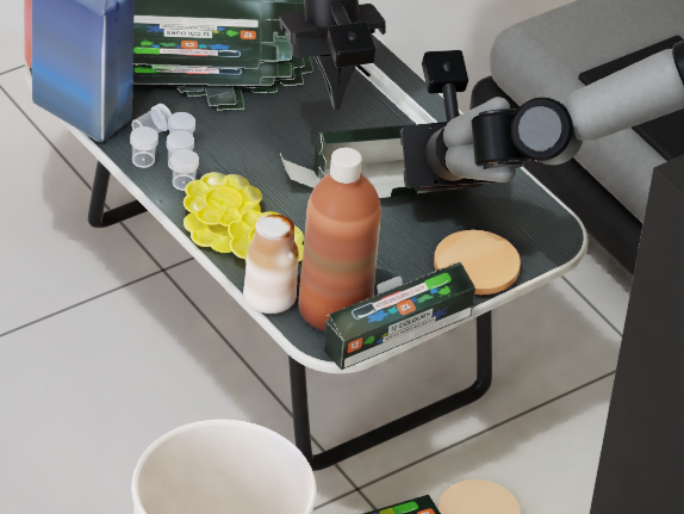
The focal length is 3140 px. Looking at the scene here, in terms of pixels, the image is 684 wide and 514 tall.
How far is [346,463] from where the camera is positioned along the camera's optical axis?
134.52 inches

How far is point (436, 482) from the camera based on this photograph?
134.07 inches

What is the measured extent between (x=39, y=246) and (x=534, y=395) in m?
0.602

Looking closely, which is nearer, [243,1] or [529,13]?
[243,1]

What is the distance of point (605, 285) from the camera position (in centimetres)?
365.3

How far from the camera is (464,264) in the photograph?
3.273 m

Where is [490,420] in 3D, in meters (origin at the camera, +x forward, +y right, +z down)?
(3.480, 0.164, 0.181)

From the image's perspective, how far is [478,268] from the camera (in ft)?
10.725

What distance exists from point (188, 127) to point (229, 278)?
20.4 cm

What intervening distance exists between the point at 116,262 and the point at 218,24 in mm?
310

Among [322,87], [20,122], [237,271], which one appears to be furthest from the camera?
[20,122]

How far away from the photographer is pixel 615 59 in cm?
363.9

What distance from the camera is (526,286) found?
327.4 cm

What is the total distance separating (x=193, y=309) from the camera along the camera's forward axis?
3577mm

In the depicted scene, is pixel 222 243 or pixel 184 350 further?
pixel 184 350

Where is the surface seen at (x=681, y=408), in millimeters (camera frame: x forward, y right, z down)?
(3006, 325, 145)

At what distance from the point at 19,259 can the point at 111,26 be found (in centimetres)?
43.1
